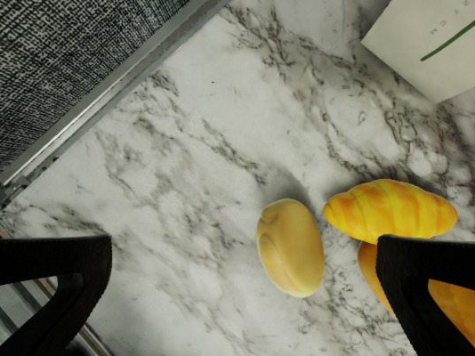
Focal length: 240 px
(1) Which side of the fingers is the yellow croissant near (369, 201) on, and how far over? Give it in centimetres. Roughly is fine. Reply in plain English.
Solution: Roughly 11 centimetres to the right.
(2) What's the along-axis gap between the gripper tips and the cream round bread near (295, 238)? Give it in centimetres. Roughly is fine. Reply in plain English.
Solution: About 12 centimetres, forward only.
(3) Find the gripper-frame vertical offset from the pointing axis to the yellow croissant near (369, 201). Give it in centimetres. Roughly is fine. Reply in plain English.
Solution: Go 2 centimetres down.
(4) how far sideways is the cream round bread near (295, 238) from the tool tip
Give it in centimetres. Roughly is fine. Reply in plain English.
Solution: Should be 4 centimetres to the right.
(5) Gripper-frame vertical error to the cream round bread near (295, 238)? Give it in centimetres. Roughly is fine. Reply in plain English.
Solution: Move 5 centimetres down.
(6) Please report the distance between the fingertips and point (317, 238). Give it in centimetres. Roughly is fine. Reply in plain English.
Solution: 16 centimetres.
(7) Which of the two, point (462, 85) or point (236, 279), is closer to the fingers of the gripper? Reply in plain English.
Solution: That would be point (236, 279).
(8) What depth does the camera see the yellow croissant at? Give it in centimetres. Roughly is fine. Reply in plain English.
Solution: That's 21 centimetres.
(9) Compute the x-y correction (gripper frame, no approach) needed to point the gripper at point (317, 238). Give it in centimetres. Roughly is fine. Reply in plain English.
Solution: It's 6 centimetres to the right and 6 centimetres down.
